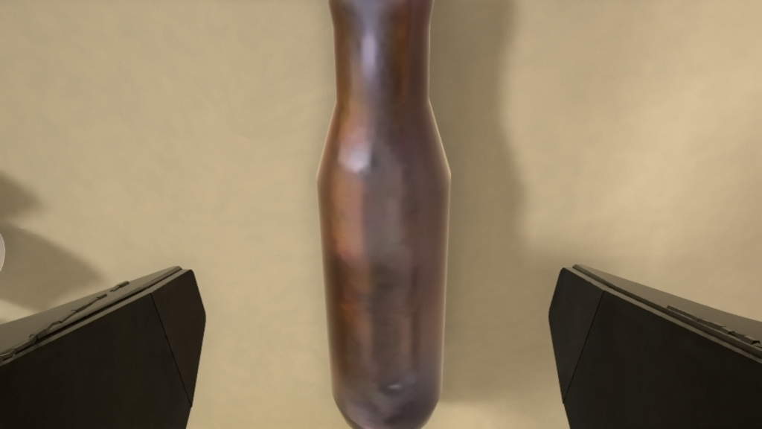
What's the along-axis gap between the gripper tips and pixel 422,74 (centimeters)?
1.8 cm.

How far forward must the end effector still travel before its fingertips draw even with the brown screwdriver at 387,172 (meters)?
0.010 m.

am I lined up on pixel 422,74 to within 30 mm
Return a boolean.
True

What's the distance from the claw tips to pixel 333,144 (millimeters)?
18 mm.

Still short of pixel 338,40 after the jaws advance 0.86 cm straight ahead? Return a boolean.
True

